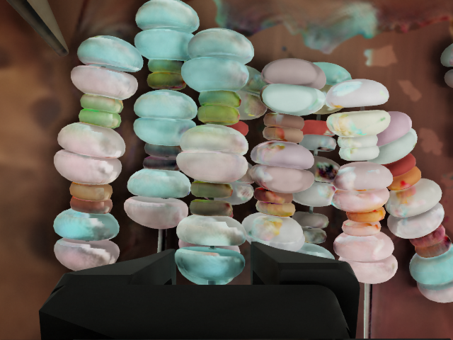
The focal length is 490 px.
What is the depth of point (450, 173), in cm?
25.5
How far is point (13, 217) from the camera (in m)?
0.214
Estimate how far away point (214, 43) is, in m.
0.185
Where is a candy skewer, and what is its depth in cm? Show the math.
Location: (214, 149)
Endpoints: (177, 154), (244, 157)
Apparent size = √((244 - 177)² + (157 - 154)²) = 67 px
Actual size ≈ 2.6 cm
Distance = focal length · actual size / apparent size = 490 · 2.6 / 67 = 19.0 cm
